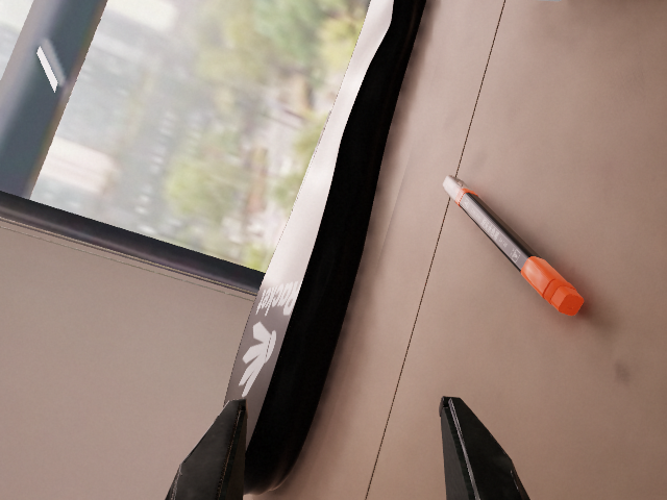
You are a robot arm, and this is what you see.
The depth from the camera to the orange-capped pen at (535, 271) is two hundred forty millimetres.
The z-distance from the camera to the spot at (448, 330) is three hundred thirteen millimetres.
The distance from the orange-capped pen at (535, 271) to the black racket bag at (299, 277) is two hundred fifty-six millimetres.
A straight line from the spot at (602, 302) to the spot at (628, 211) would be thirty-seven millimetres long.
